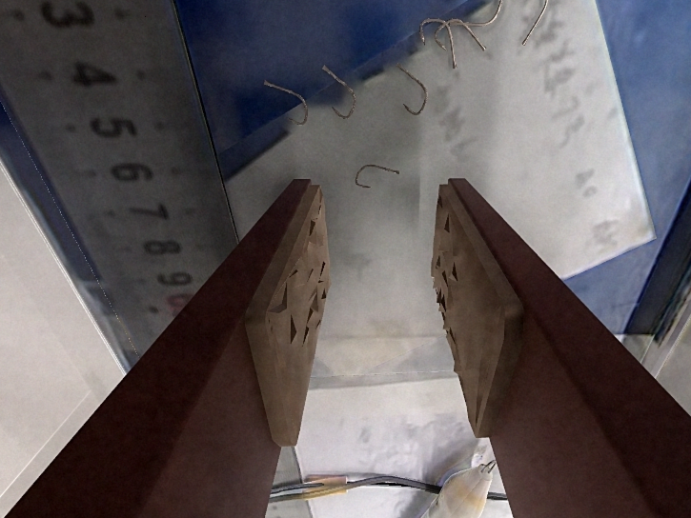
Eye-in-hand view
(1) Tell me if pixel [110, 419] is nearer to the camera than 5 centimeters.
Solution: yep
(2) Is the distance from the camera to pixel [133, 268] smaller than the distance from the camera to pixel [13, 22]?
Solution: nope
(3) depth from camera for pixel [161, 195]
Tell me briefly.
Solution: About 8.8 centimeters.
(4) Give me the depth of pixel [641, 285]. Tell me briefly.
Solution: Approximately 9.1 centimeters.
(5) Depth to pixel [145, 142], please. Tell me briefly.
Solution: Close to 8.1 centimeters.
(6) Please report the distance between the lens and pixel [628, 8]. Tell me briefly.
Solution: It's roughly 5.8 centimeters from the lens.
